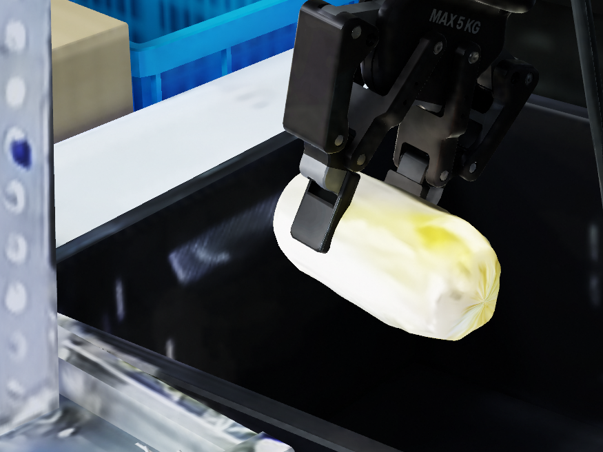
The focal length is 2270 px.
1. Distance of point x=533, y=220 from the lens?
[a] 112.2 inches
[b] 54.9 inches
[b] 54.9 inches
2. Judging from the image, how far is the leafy vegetable at x=418, y=282 from point x=307, y=79?
[a] 8.1 inches
[b] 3.8 inches
[c] 1.7 inches
[d] 17.5 inches
[b] 3.8 inches
3. does the slotted angle post at x=18, y=402 exceed 17 inches in distance from the camera
[a] No
[b] Yes
[b] Yes
